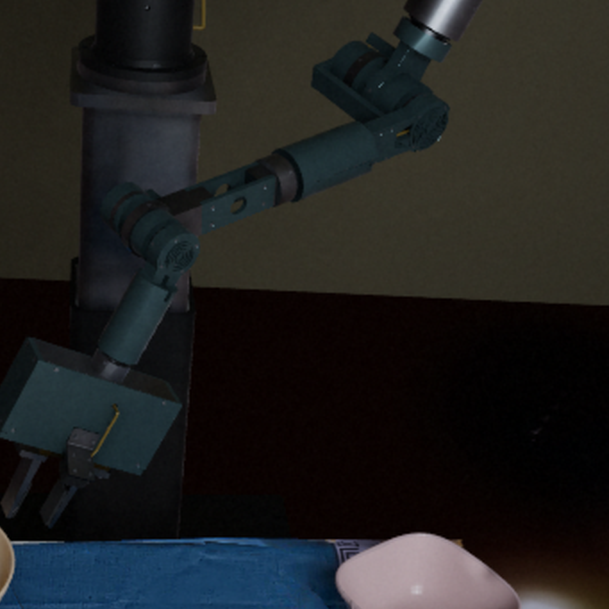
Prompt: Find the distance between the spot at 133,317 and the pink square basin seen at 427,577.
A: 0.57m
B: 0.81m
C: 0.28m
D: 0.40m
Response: D

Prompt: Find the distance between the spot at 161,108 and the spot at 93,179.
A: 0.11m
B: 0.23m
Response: A

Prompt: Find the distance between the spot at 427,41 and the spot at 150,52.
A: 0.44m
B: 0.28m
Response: B

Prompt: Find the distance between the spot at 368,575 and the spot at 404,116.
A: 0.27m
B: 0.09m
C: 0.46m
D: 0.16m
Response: C

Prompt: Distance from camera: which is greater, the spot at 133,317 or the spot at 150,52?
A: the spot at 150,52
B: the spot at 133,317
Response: A

